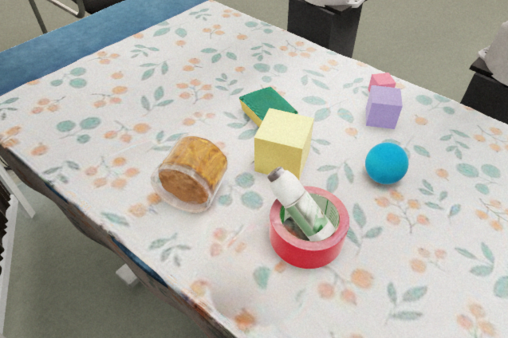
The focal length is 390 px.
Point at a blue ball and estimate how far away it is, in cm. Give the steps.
Location: (379, 167)
Opposite edges: (365, 163), (408, 163)
Size in the image = 408 − 365 = 43 px
True size ≈ 6.1 cm
Distance from the camera = focal length × true size ÷ size in the image = 390 × 6.1 ÷ 43 = 55.3 cm
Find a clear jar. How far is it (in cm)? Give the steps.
Location: (206, 154)
Opposite edges: (172, 144), (225, 173)
Size in the image = √((225 − 172)² + (173 − 144)²) = 60 px
True size ≈ 8.0 cm
Distance from the camera = focal length × true size ÷ size in the image = 390 × 8.0 ÷ 60 = 52.0 cm
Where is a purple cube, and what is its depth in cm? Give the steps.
Location: (379, 100)
Opposite edges: (381, 127), (386, 86)
Size in the image = √((386 − 381)² + (127 − 86)²) = 41 px
True size ≈ 6.9 cm
Distance from the camera = focal length × true size ÷ size in the image = 390 × 6.9 ÷ 41 = 65.6 cm
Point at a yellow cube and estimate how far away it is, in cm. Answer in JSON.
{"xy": [277, 128], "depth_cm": 55.9}
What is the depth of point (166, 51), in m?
0.808
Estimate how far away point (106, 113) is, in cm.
67.0
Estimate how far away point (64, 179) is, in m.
0.568
